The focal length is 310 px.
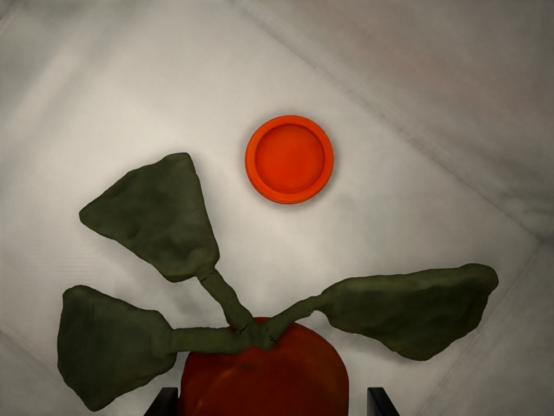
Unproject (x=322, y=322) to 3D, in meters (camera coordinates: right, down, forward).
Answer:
(0.028, 0.069, 0.188)

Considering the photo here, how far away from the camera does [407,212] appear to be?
18.8 cm

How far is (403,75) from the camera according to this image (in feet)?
0.502

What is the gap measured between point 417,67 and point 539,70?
0.047 m

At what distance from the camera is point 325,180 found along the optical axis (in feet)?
0.586

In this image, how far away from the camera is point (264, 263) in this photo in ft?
0.622

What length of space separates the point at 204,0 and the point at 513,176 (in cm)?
20.4

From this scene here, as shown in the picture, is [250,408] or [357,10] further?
[357,10]

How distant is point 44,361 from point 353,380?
18.9cm

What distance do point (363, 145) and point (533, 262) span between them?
12.1cm

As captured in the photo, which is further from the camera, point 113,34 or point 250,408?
point 113,34

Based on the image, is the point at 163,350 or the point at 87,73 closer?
the point at 163,350

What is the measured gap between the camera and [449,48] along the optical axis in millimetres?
125

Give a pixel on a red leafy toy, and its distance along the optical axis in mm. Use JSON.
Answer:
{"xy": [309, 375], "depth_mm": 125}

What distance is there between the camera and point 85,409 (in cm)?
18.5

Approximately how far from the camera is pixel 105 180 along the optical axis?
7.62 inches

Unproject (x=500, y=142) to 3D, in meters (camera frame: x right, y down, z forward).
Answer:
(0.106, -0.031, 0.148)

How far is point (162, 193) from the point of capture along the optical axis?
0.543 ft
